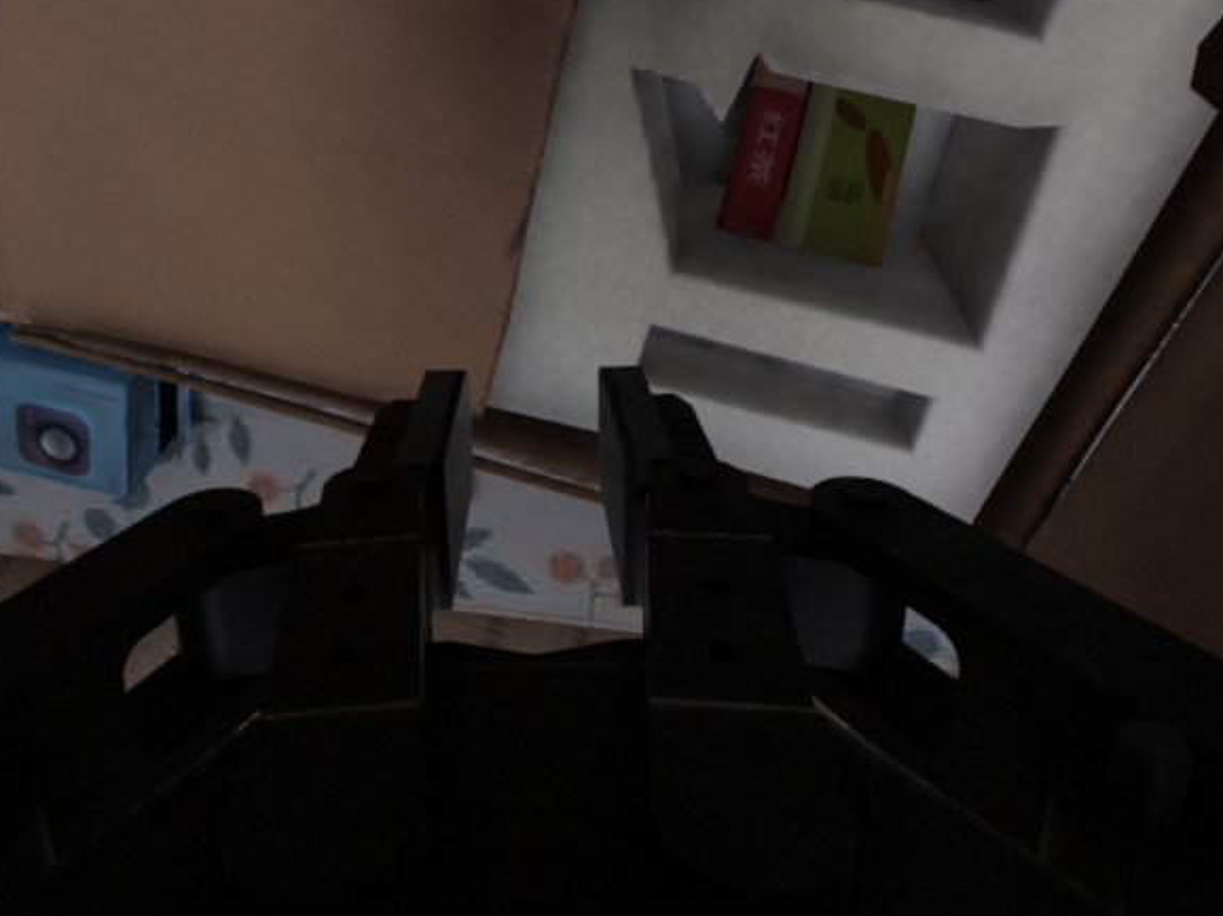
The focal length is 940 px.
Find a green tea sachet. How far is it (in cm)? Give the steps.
Location: (817, 199)
Edges: (793, 161), (899, 187)
Size in pixels = sqrt((899 - 793)**2 + (187 - 161)**2) = 109 px
Real size ~ 3.4 cm
Depth = focal length * real size / size in pixels = 940 * 3.4 / 109 = 29.3 cm
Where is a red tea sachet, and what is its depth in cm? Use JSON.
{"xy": [741, 191], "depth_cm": 30.3}
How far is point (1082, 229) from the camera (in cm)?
24.3
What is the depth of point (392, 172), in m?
0.26
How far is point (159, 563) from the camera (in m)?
0.10
